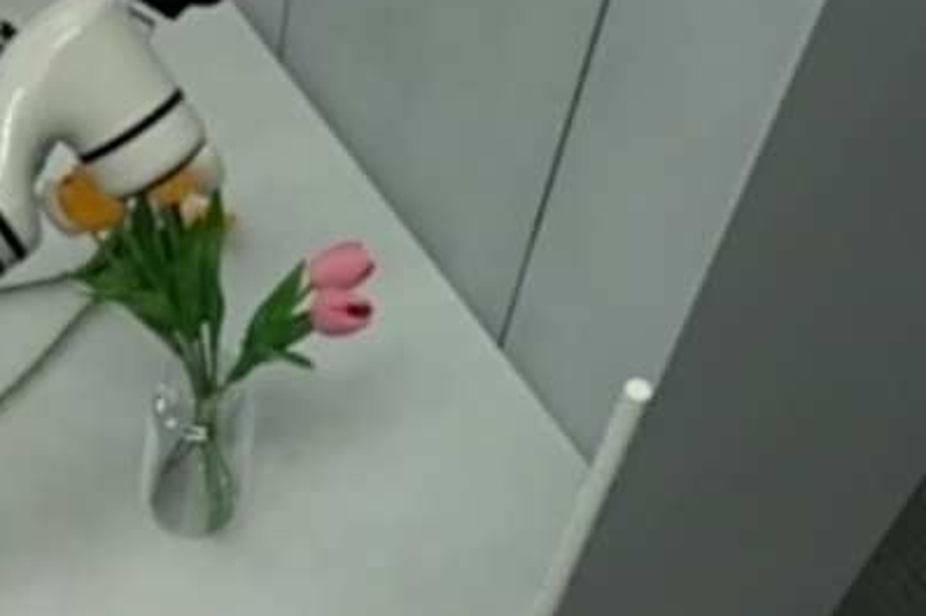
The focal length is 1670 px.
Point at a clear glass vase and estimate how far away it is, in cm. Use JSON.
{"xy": [183, 435], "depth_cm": 121.5}
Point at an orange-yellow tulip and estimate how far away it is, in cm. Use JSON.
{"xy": [78, 206], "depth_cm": 111.9}
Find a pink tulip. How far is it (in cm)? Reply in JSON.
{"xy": [348, 257], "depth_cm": 112.4}
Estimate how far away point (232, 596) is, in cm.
129.1
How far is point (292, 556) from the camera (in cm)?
132.4
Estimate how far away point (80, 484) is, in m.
1.331
